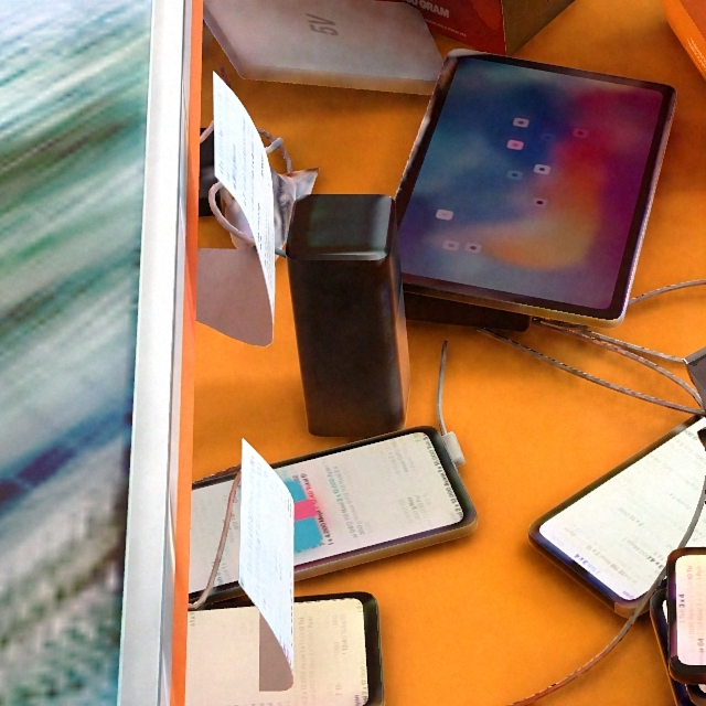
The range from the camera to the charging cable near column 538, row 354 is 5.2 ft.
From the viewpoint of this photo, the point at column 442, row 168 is 5.4 ft away.
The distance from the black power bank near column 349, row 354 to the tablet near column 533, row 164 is 0.7 ft.
